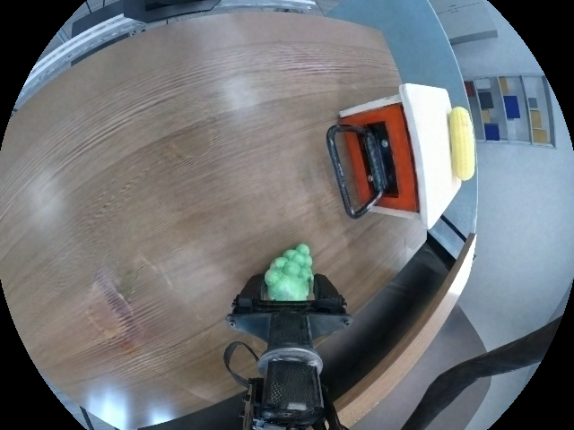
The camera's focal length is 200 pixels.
Where along the depth axis is the yellow toy corn near (460, 150), counting from the camera (centimeters)? -> 18
What's the depth to the white drawer box near (401, 174) (centimeters)? -> 19
Judging from the image, how far is the green toy grapes near (293, 266) from the white drawer box near (401, 174) (centimeters)? -> 15
I need the actual distance from the yellow toy corn near (460, 150) to the point at (124, 267), not the on-screen one. (Unit: centimeters) -> 39
Is it the point at (213, 356) or the point at (124, 267) that's closer to the camera? -> point at (124, 267)
